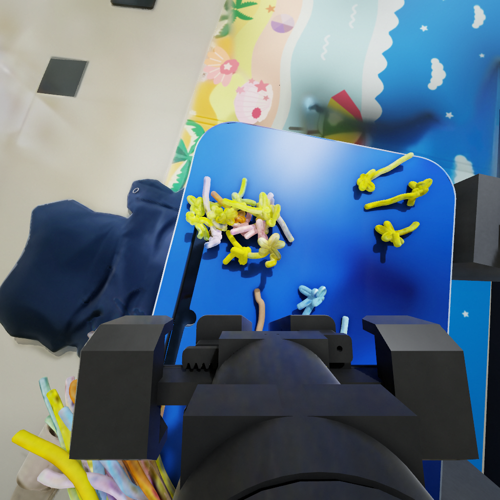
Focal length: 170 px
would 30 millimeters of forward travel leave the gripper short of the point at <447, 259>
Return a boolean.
True
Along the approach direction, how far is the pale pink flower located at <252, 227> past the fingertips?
43 millimeters
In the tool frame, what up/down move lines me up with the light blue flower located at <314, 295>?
Up 28 millimeters
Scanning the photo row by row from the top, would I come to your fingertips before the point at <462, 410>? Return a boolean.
True
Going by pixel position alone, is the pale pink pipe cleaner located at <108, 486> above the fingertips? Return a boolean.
False
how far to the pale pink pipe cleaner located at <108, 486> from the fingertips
220 millimeters
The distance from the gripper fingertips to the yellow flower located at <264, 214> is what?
131 millimeters
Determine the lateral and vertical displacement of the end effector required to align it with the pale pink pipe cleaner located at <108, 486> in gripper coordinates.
Left 152 millimeters / down 157 millimeters
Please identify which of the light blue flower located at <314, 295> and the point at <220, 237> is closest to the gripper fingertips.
The light blue flower located at <314, 295>
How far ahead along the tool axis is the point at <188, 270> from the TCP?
230 millimeters
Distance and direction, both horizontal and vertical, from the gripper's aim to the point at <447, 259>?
Right 271 millimeters / up 75 millimeters
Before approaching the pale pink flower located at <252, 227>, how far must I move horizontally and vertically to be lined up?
Left 7 millimeters / up 116 millimeters
